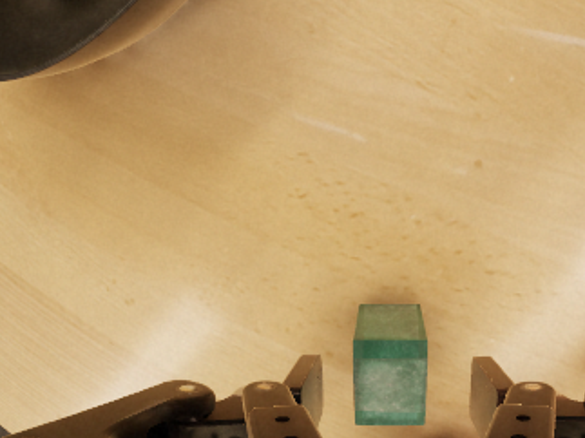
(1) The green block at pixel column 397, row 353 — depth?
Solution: roughly 15.8 cm
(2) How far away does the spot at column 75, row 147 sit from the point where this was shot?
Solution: roughly 21.7 cm
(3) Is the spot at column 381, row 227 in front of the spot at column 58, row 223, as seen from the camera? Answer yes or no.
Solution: yes
